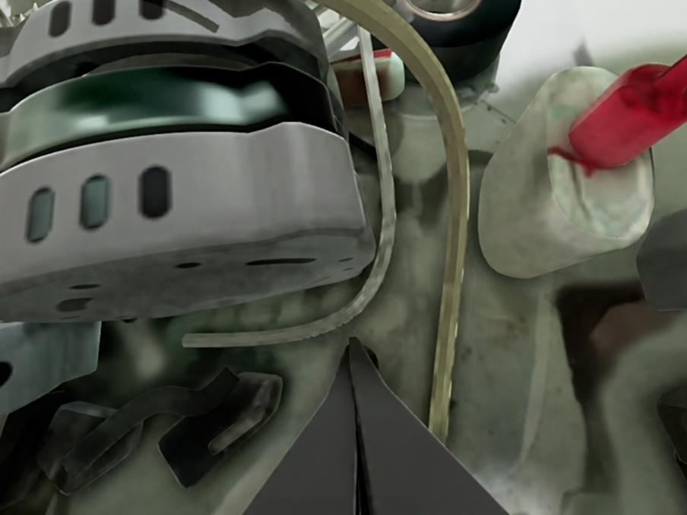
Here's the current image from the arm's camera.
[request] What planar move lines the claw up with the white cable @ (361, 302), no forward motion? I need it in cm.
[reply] right by 0.3 centimeters; up by 1.7 centimeters
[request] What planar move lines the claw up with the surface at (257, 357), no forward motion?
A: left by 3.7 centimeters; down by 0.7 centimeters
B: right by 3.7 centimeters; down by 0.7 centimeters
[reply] A: left by 3.7 centimeters; down by 0.7 centimeters
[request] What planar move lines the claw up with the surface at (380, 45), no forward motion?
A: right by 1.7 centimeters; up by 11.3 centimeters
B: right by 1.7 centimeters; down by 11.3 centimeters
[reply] A: right by 1.7 centimeters; up by 11.3 centimeters
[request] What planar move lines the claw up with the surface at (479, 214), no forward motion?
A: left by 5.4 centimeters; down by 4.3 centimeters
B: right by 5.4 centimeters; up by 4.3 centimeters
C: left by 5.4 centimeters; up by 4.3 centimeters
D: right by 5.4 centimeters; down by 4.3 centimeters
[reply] B: right by 5.4 centimeters; up by 4.3 centimeters
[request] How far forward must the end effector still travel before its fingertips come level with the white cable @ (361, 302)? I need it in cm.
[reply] 0.7 centimeters
